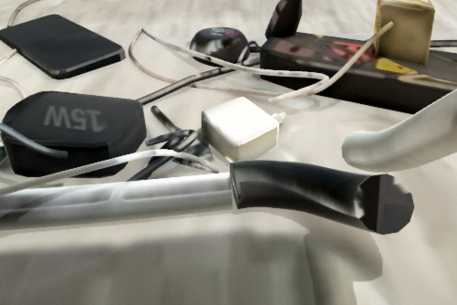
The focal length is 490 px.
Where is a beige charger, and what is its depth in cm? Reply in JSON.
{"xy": [410, 34], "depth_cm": 41.0}
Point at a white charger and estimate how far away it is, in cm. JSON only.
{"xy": [233, 125], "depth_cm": 35.3}
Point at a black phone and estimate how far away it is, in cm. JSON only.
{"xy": [79, 47], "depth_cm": 51.5}
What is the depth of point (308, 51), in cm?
44.6
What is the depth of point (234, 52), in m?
0.491
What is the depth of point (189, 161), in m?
0.353
